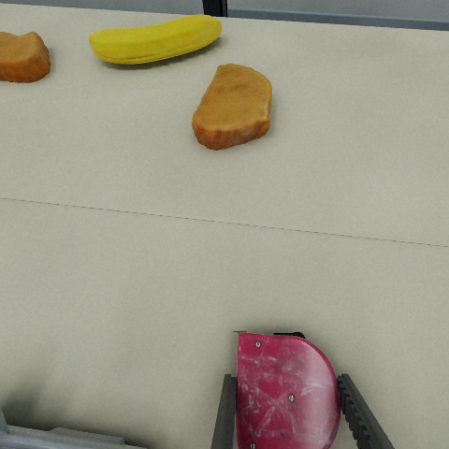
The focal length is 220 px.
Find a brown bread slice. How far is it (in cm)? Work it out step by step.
Pixel: (239, 99)
Endpoints: (199, 105), (270, 110)
Size in the image = sqrt((270 - 199)^2 + (110 - 105)^2) = 71 px
Real size ≈ 7.6 cm
Distance from the camera = focal length * real size / size in the image = 220 * 7.6 / 71 = 23.5 cm
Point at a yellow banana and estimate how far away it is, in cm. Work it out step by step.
Pixel: (148, 48)
Endpoints: (91, 50), (221, 30)
Size in the image = sqrt((221 - 91)^2 + (50 - 30)^2) = 132 px
Real size ≈ 17.5 cm
Distance from the camera = focal length * real size / size in the image = 220 * 17.5 / 132 = 29.2 cm
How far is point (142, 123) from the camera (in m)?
0.25
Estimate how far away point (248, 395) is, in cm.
11.9
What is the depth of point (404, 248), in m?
0.18
